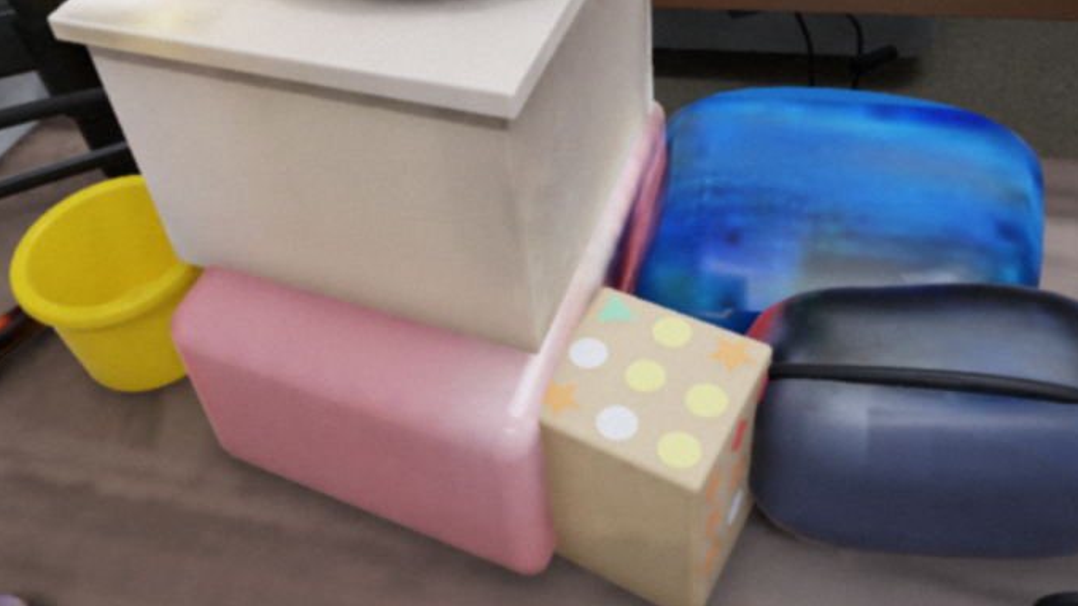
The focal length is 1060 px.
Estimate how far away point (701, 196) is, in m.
0.385
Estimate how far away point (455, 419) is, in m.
0.303
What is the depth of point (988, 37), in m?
1.743
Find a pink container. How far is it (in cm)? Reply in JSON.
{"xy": [399, 452], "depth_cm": 32.5}
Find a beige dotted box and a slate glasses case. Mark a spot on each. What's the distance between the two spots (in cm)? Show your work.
Beige dotted box: at (639, 497), depth ≈ 29.4 cm
Slate glasses case: at (1013, 395), depth ≈ 28.2 cm
Difference in the image plane ≈ 10.2 cm
Depth difference = 29.4 − 28.2 = 1.2 cm
Straight-line distance = √(difference in the image plane² + depth difference²) = √(10.2² + 1.2²) = 10.3 cm
